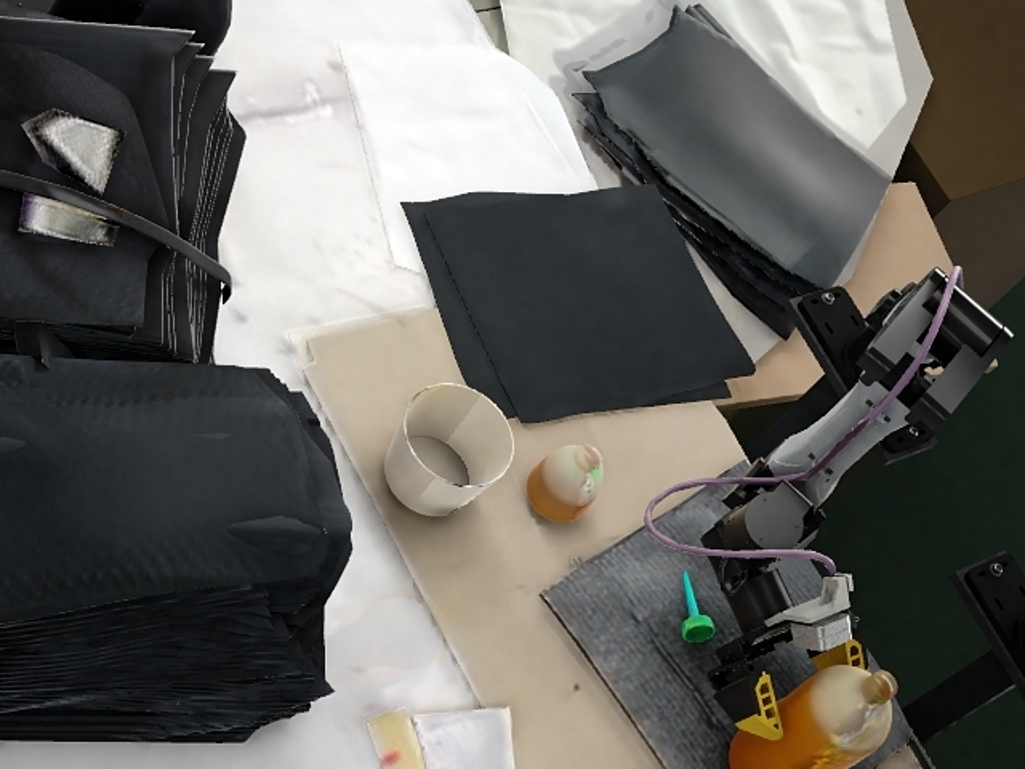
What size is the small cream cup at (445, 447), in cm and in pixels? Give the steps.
Physical span ≈ 12.9 cm
Opposite edges: (397, 496), (491, 402)
Span in pixels = √((491 − 397)² + (496 − 402)²) = 133 px
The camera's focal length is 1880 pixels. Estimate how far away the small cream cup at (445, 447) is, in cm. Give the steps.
Depth = focal length × physical span / span in pixels = 1880 × 12.9 / 133 = 182.3 cm
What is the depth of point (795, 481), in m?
1.757
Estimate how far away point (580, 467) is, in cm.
183.7
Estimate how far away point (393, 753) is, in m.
1.689
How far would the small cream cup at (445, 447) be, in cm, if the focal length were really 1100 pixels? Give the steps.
Depth = focal length × physical span / span in pixels = 1100 × 12.9 / 133 = 106.7 cm
